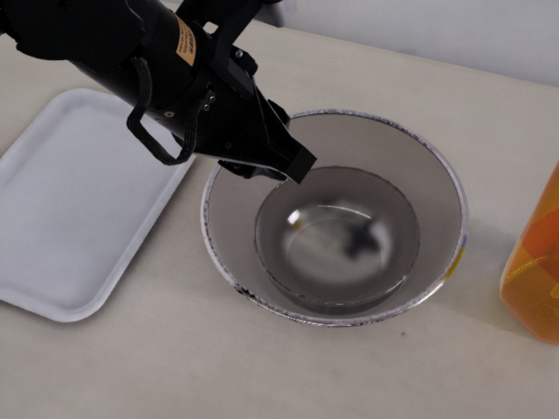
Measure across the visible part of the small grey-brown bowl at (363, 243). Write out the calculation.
True size ≈ 13.8 cm
Edges: (263, 270), (414, 209)
Apparent size = sqrt((414 - 263)^2 + (270 - 209)^2) = 163 px
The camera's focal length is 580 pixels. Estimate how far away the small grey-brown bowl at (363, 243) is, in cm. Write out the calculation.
Depth = focal length * true size / apparent size = 580 * 13.8 / 163 = 49.1 cm
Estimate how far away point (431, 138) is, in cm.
62.3
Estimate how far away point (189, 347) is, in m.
0.496
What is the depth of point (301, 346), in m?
0.492
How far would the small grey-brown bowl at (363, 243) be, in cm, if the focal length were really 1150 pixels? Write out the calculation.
Depth = focal length * true size / apparent size = 1150 * 13.8 / 163 = 97.4 cm
